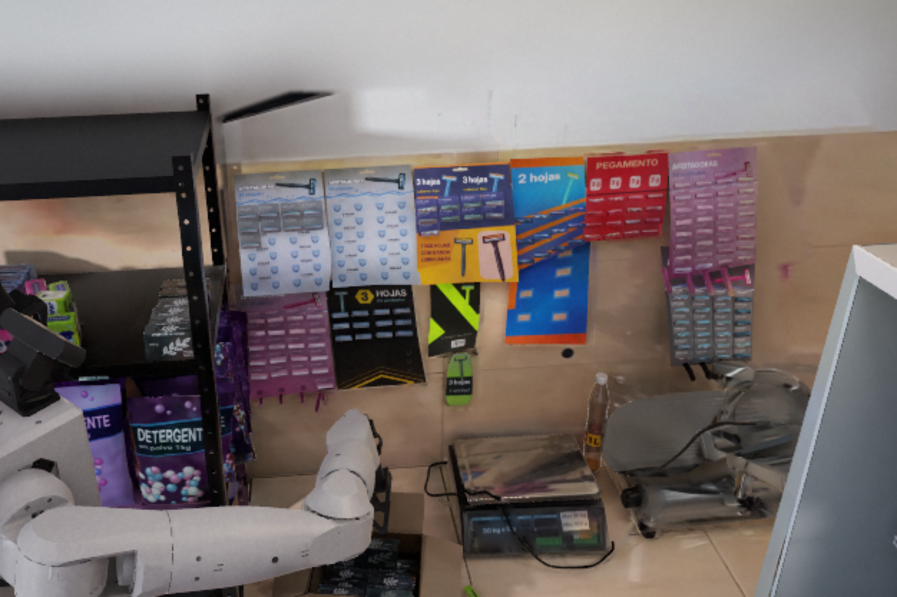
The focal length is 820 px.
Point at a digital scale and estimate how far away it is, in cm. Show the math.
Pixel: (585, 533)
Edge pixels: (513, 528), (607, 524)
Apparent size = sqrt((607 - 513)**2 + (528 - 524)**2) = 94 px
Real size ~ 23.1 cm
Depth = focal length * real size / apparent size = 820 * 23.1 / 94 = 201.5 cm
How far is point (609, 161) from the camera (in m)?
1.94
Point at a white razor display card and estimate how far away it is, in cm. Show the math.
Pixel: (297, 204)
Edge pixels: (278, 171), (288, 293)
Apparent size = sqrt((288 - 278)**2 + (293 - 171)**2) = 122 px
Real size ~ 29.5 cm
Depth = focal length * real size / apparent size = 820 * 29.5 / 122 = 198.3 cm
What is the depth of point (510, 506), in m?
2.04
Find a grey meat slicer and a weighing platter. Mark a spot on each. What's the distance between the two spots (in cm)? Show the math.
Grey meat slicer: at (744, 464), depth ~ 199.5 cm
Weighing platter: at (497, 464), depth ~ 212.8 cm
Difference in the image plane ~ 57.7 cm
Depth difference = 212.8 - 199.5 = 13.3 cm
Distance = sqrt(difference in the image plane**2 + depth difference**2) = sqrt(57.7**2 + 13.3**2) = 59.2 cm
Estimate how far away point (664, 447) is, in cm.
206.6
